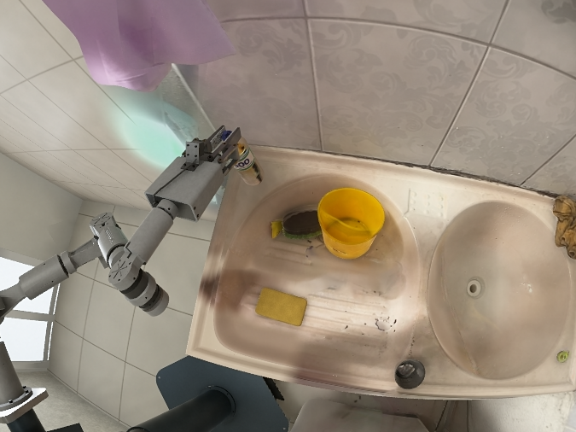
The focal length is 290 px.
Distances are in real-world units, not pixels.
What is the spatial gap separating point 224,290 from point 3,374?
0.554 m

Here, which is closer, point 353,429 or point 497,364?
point 497,364

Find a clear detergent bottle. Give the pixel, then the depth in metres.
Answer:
(253, 176), 0.666 metres

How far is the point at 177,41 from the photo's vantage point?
0.710 ft

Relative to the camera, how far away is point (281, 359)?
59.2 cm

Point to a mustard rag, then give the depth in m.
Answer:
(567,215), 0.514 m

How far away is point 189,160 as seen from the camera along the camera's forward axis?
45.6cm

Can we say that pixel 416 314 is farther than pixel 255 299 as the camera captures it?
No

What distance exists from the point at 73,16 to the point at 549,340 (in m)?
1.100

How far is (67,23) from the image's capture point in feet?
0.706

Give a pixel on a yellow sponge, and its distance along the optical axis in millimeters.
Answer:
(295, 312), 653 millimeters

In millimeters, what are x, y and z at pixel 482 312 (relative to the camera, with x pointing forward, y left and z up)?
(719, -596, -292)

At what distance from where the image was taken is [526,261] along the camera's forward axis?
2.151 ft

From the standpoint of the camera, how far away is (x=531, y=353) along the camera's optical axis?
51.2cm

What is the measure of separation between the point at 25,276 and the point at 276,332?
595 millimetres

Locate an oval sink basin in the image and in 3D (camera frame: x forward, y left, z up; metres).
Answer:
[497, 330], at (0.664, -0.623, -0.337)

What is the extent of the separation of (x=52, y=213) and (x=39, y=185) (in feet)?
0.802

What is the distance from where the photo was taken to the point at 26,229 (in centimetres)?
144.7

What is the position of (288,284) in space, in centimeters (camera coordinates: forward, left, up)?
(71.0, -0.2, -17.0)

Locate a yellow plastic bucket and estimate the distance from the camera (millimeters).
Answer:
(356, 219), 792 millimeters

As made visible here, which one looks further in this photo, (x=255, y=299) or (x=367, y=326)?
(x=255, y=299)

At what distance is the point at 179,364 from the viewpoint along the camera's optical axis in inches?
46.71
